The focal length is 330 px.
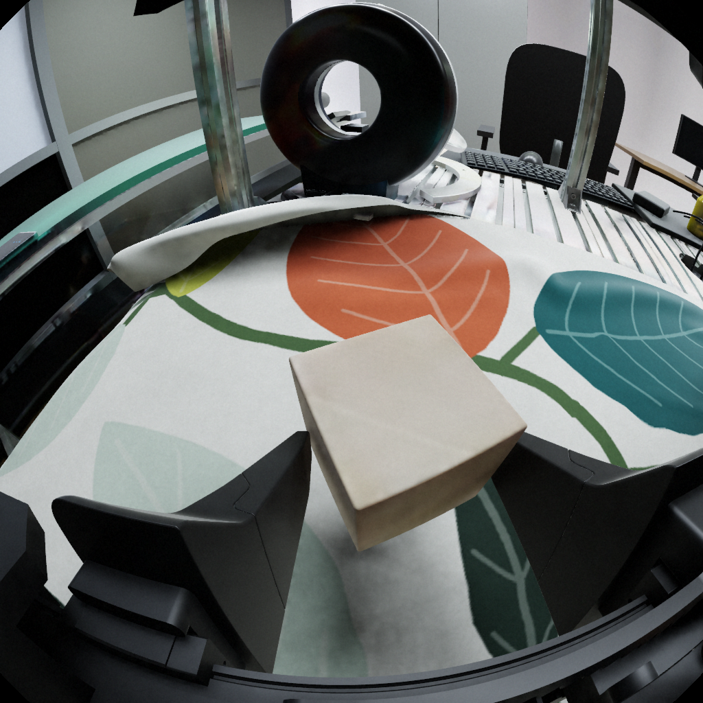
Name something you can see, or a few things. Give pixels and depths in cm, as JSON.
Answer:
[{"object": "flat grey slab", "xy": [11, 249], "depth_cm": 46.9}, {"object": "keyboard", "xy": [474, 160], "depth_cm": 54.1}, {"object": "black square box", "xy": [660, 206], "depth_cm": 39.2}]

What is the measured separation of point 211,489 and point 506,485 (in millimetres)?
140

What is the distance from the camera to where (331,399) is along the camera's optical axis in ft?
0.273

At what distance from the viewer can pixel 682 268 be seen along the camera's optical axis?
0.302m

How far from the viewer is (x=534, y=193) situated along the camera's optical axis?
436 millimetres

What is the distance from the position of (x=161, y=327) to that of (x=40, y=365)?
1.679 m

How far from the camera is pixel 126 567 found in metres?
0.036

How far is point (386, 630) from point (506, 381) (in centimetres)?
15.6

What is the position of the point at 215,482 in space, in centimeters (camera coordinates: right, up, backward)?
(-7.2, -6.9, -15.4)

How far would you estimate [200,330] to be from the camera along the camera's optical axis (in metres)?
0.234

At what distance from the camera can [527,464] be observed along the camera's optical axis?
0.253 feet

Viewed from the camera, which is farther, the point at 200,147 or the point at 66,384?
the point at 200,147

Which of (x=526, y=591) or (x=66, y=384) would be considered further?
(x=66, y=384)

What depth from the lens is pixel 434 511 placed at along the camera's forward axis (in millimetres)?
95

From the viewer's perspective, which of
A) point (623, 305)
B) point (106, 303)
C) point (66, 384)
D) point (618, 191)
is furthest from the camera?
point (106, 303)

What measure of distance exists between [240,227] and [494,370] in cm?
23.3

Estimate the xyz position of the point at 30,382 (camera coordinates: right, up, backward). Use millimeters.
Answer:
(-1582, -151, -1062)

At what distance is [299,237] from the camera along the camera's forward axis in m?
0.324
